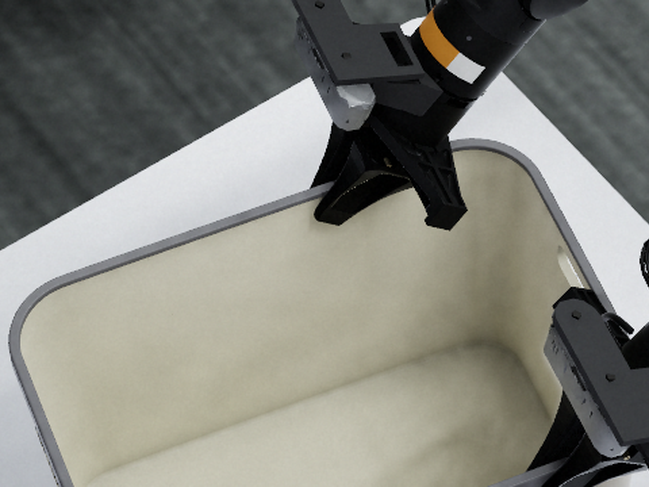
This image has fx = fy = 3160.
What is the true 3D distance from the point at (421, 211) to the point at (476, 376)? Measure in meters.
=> 0.16
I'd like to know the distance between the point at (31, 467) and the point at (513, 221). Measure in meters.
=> 0.39
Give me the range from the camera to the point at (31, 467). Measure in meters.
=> 2.18
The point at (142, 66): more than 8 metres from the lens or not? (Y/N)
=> N
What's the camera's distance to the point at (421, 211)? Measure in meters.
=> 2.05
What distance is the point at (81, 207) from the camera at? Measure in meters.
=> 2.31
